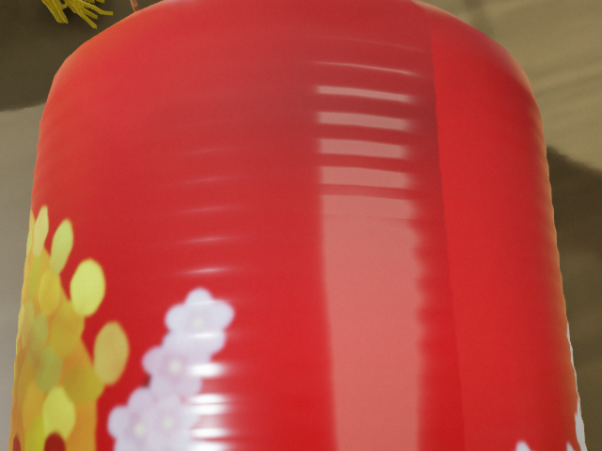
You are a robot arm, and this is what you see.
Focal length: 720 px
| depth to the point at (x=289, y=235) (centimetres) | 10.0 |
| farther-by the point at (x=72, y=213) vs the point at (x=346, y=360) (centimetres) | 2.0 |
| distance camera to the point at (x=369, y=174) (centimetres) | 10.4 |
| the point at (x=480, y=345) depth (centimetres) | 10.2 |
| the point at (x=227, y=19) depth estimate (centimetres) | 11.1 |
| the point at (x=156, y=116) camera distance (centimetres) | 10.9 |
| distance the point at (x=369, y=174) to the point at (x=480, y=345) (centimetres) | 2.9 |
